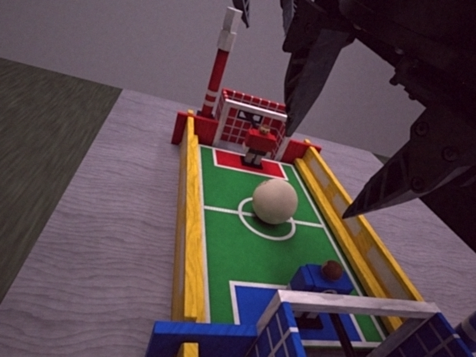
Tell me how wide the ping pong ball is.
1.5 inches
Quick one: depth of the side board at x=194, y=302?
5.5 inches
